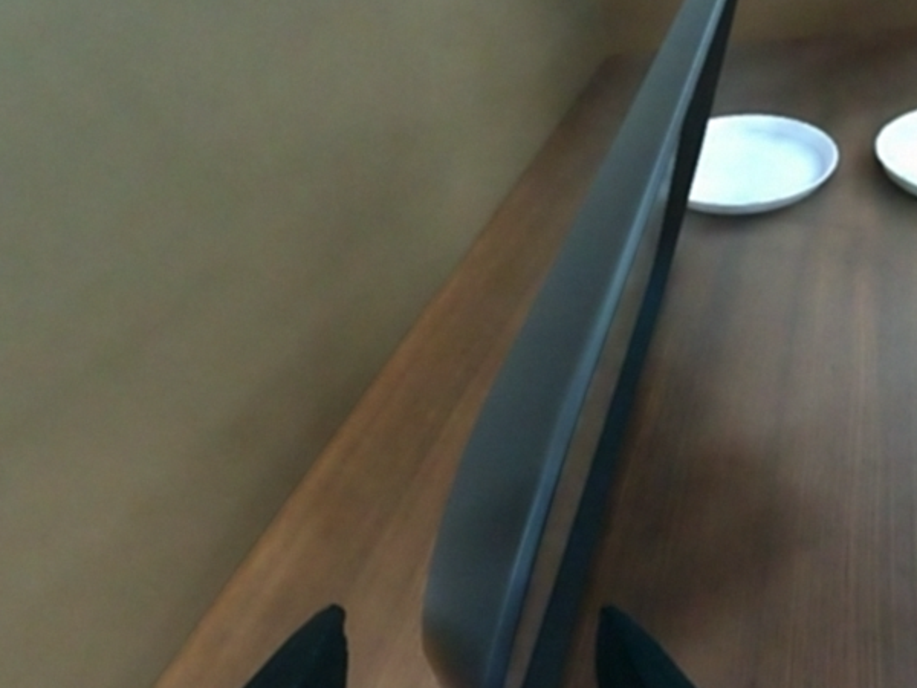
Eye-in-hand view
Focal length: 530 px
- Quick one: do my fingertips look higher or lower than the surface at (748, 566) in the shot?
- Lower.
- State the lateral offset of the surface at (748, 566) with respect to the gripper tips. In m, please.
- Right: 0.164 meters.
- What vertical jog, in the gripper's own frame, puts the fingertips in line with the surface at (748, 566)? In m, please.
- Down: 0.156 meters.
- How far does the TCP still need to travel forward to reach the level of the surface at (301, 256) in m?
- Approx. 0.334 meters.
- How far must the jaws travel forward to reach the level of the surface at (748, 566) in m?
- Approx. 0.193 meters.
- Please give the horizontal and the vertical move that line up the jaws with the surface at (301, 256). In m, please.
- Left: 0.130 meters, up: 0.003 meters.
